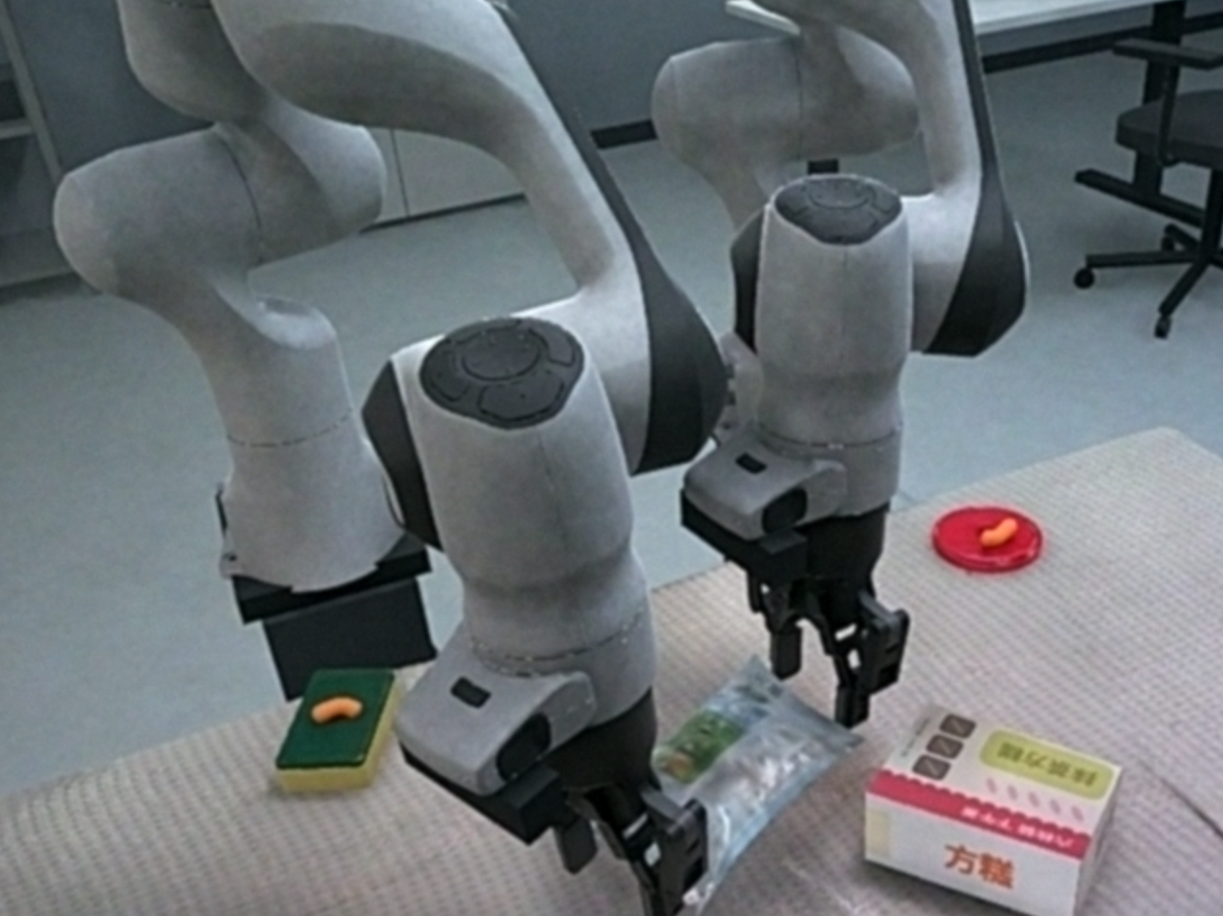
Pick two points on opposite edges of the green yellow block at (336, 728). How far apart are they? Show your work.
Actual size ≈ 7.2 cm
Edges: (295, 715), (384, 745)
Size in the image = √((384 − 295)² + (745 − 715)²) = 94 px
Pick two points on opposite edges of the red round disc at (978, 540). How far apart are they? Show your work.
Actual size ≈ 9.8 cm
Edges: (931, 540), (1042, 540)
Size in the image = 1042 − 931 = 111 px
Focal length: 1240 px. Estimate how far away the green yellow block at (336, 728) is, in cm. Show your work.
Depth = focal length × actual size ÷ size in the image = 1240 × 7.2 ÷ 94 = 95.0 cm
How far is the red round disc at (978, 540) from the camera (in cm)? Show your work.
Depth = focal length × actual size ÷ size in the image = 1240 × 9.8 ÷ 111 = 109.5 cm
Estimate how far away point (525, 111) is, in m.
0.624
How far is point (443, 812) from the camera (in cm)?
89.2
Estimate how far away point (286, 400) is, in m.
1.028
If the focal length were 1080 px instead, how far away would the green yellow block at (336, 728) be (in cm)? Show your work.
Depth = focal length × actual size ÷ size in the image = 1080 × 7.2 ÷ 94 = 82.7 cm
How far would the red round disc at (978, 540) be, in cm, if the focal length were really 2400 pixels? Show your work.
Depth = focal length × actual size ÷ size in the image = 2400 × 9.8 ÷ 111 = 211.9 cm
